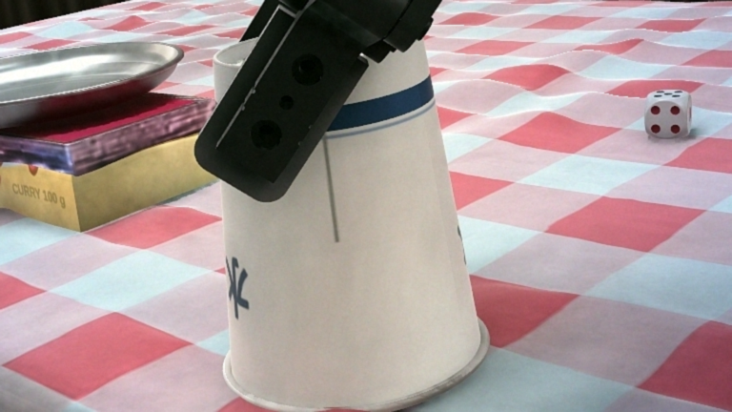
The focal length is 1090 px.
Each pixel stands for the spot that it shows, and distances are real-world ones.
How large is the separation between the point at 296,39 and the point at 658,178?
0.23 meters

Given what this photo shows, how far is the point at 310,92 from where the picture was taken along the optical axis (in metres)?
0.22

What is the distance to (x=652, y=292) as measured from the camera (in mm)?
316

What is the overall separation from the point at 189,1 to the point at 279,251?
0.86 metres

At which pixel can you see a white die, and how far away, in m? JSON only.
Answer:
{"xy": [664, 104], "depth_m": 0.456}

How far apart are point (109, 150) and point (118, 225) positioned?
0.03 m

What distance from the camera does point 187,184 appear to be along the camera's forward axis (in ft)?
1.53

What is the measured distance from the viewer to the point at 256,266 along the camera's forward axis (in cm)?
26.7

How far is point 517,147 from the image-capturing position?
47.2 cm

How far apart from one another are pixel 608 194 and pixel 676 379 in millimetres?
144

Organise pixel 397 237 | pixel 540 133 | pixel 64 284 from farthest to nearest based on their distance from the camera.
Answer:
pixel 540 133 → pixel 64 284 → pixel 397 237

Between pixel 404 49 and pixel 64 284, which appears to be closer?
pixel 404 49

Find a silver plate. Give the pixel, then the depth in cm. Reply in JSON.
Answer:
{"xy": [140, 66], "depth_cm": 54.8}

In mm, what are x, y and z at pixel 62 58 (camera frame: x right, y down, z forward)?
(-158, -76, 569)

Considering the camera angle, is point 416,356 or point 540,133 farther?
point 540,133

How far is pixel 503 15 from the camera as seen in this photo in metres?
0.81

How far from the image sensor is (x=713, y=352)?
10.81 inches

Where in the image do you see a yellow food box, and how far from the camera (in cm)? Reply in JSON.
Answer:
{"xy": [160, 161], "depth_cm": 45.7}

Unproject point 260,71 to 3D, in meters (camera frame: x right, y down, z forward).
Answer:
(-0.022, -0.028, 0.227)

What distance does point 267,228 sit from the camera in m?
0.26
